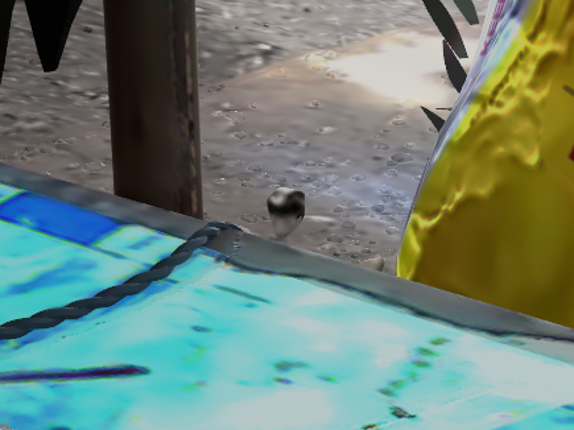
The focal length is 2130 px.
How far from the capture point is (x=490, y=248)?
1.629m

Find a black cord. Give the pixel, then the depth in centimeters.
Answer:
[81, 307], 71.5 centimeters

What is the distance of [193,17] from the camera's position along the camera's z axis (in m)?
1.612

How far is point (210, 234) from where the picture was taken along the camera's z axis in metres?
0.766

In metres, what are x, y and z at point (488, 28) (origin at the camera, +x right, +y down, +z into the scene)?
(0.159, -0.147, 1.669)

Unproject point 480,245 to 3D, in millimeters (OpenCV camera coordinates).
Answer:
(149, 24, 1633)

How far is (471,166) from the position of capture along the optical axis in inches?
63.75

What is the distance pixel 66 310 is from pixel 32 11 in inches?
29.64

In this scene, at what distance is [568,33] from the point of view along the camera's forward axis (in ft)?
5.129

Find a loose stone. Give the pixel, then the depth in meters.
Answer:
(281,213), 2.287 meters

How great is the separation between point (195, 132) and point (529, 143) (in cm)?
26.1

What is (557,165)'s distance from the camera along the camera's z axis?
1.580 m

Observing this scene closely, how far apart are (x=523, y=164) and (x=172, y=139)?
27.0 centimetres

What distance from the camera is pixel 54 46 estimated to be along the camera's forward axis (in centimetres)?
142.9

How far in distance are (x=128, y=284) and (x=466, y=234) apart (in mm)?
929

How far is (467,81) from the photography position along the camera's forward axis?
5.549 ft
